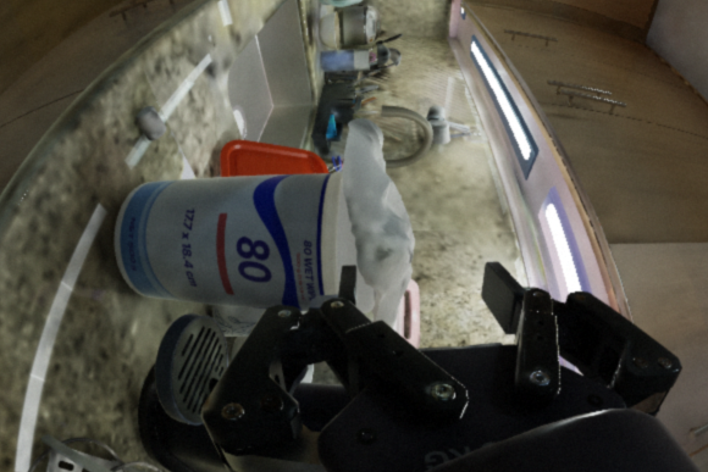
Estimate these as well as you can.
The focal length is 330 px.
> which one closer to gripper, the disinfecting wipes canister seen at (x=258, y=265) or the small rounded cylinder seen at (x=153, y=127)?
The disinfecting wipes canister is the nearer one.
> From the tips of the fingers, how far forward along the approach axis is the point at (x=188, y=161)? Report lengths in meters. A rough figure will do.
Approximately 0.19 m.
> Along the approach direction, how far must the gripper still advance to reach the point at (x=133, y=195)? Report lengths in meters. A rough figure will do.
Roughly 0.08 m ahead of the tips.
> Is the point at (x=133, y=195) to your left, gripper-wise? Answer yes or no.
Yes.
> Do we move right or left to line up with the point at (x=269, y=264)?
I'd say left.
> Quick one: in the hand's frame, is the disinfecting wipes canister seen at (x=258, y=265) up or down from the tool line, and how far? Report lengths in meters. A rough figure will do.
You'd move 0.01 m down.
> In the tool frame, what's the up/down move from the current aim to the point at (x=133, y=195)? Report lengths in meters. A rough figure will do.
Estimate: 0.03 m up.
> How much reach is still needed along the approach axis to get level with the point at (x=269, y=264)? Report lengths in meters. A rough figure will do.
About 0.04 m.
